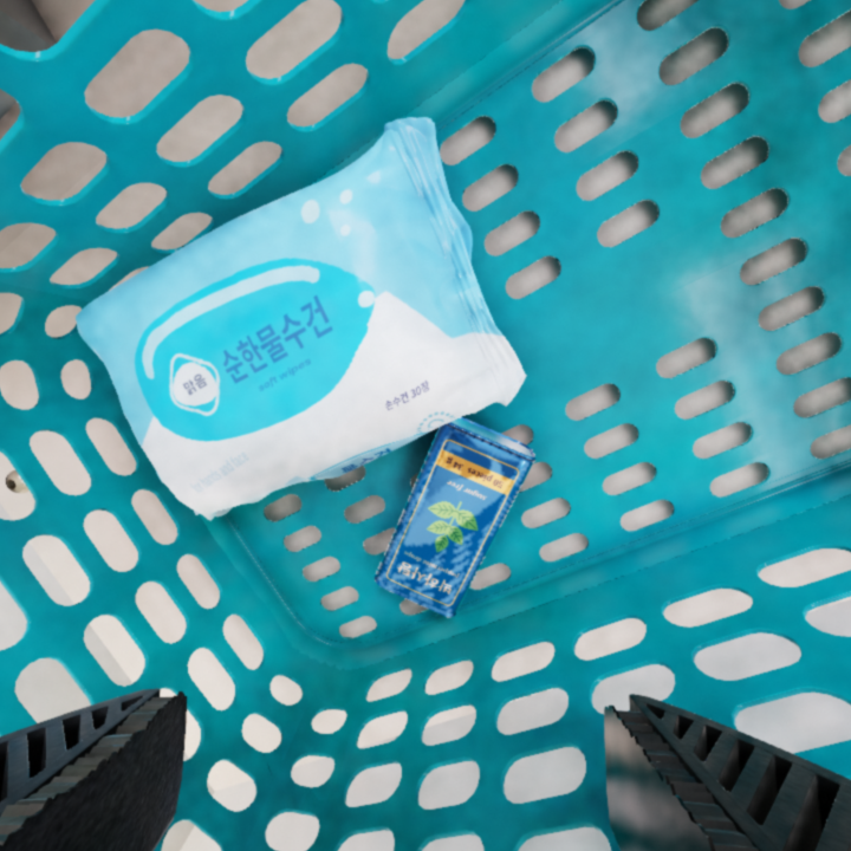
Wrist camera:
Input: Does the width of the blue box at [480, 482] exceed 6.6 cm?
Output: nope
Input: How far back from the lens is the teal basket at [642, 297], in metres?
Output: 0.142
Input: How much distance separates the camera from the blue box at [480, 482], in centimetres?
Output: 14.4
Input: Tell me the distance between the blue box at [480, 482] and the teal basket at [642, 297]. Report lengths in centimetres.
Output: 9.2
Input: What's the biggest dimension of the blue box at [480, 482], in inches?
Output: 3.1
